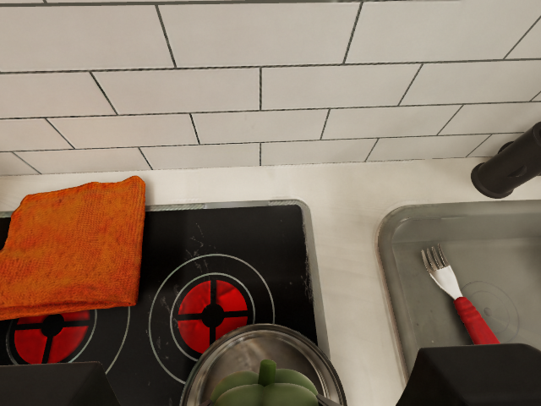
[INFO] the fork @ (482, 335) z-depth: 26.7 centimetres
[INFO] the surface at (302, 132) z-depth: 23.3 centimetres
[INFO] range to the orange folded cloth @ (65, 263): 21.7 centimetres
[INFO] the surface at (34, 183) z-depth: 25.7 centimetres
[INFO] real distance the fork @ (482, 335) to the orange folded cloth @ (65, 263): 35.5 centimetres
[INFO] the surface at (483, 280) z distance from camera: 30.2 centimetres
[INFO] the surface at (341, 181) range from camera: 27.0 centimetres
